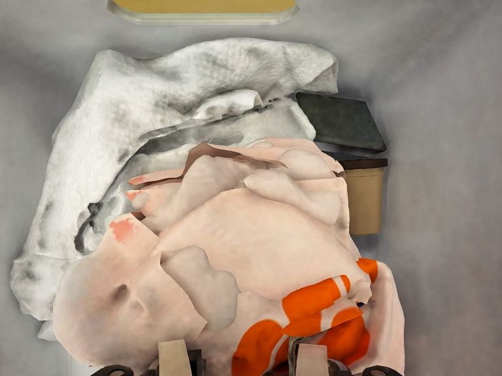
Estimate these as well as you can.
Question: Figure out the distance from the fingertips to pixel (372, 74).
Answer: Pixel (372, 74) is 210 millimeters away.

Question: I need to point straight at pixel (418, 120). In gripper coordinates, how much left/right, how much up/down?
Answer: In the gripper frame, pointing the fingers straight at pixel (418, 120) calls for a shift of 109 millimeters to the right and 127 millimeters up.

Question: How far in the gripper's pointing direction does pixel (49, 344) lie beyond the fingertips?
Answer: Roughly 85 millimeters.

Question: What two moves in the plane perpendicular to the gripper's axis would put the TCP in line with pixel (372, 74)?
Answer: It's 95 millimeters to the right and 173 millimeters up in the gripper's frame.

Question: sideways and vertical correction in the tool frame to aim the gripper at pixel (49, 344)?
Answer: To center pixel (49, 344) on the tool axis, the gripper moves 156 millimeters to the left and 35 millimeters down.

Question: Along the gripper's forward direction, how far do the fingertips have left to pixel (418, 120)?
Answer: 34 millimeters along the approach axis.

